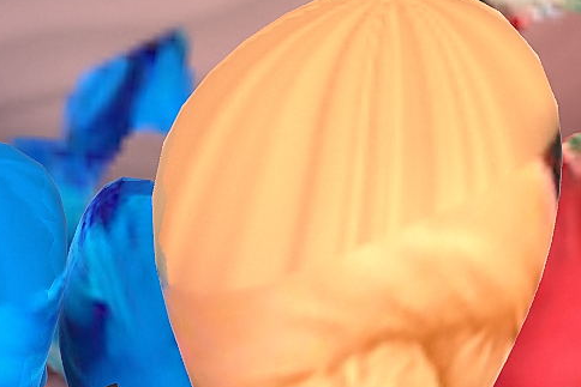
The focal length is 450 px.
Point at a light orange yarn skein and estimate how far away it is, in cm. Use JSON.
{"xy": [421, 200], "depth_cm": 8.5}
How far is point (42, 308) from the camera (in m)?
0.10
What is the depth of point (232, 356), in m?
0.09
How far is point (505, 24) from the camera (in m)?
0.09
